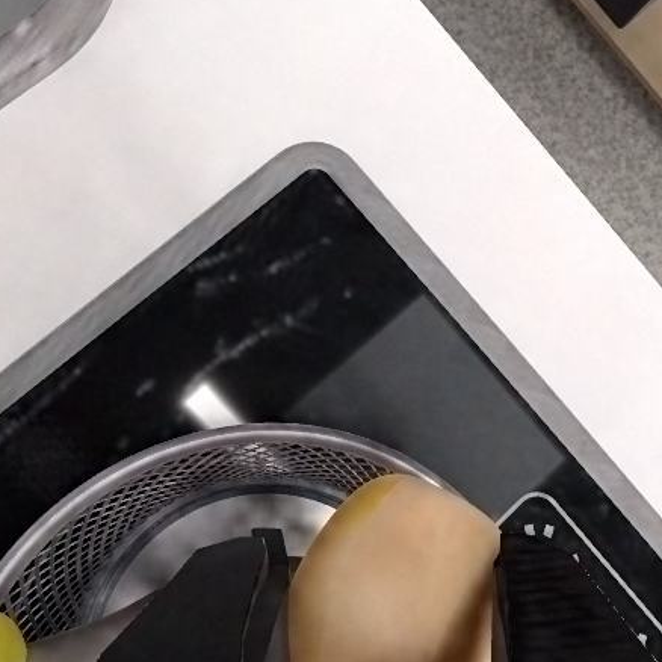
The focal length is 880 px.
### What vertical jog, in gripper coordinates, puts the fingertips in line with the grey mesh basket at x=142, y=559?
down 3.2 centimeters

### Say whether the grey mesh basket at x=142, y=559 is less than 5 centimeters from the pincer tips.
no

